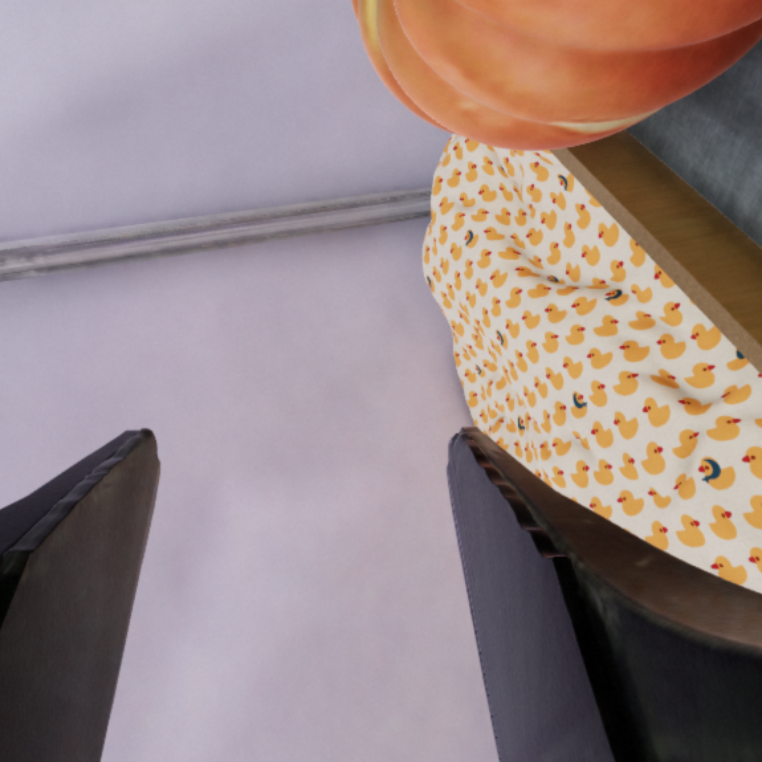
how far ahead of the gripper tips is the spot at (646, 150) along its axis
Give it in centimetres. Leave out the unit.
21.3
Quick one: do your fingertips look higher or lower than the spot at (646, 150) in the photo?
lower
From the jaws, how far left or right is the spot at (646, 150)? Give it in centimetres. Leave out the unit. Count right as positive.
+17.1
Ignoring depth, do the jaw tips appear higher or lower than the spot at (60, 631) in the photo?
higher
